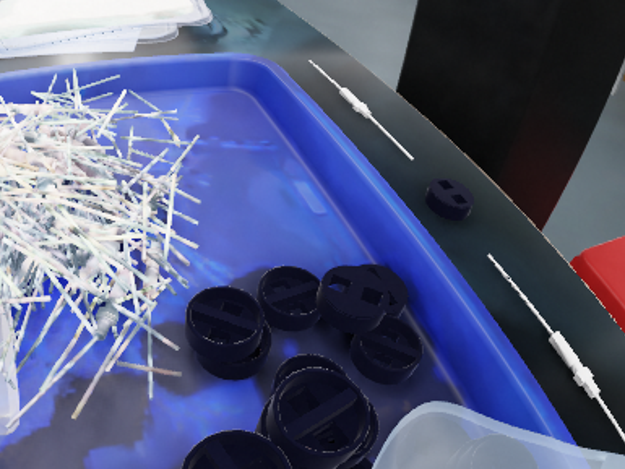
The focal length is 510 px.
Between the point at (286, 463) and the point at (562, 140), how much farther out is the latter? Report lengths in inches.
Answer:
Roughly 11.1 inches.
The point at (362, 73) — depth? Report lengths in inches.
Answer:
15.2 inches or so.
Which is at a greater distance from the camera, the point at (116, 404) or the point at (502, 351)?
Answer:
My answer is the point at (502, 351).
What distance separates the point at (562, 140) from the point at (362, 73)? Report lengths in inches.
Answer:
About 6.9 inches.
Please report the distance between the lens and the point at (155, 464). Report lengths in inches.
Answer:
I'd say 5.3 inches.
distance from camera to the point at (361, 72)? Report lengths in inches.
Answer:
About 15.3 inches.
